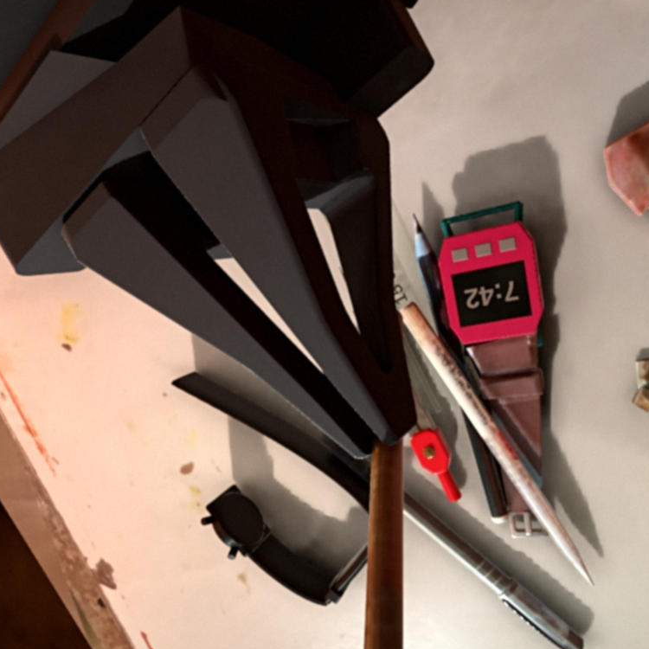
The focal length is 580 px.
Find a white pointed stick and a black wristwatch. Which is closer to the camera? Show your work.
White pointed stick: pixel (418, 324), depth ≈ 23.0 cm
Black wristwatch: pixel (246, 533), depth ≈ 28.8 cm
Depths: 23.0 < 28.8
Closer: white pointed stick
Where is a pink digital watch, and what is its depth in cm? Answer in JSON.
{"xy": [478, 273], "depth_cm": 22.0}
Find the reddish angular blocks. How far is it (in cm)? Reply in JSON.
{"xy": [640, 173], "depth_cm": 20.1}
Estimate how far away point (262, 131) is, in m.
0.100
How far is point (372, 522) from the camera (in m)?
0.121
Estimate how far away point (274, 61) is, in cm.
11.1
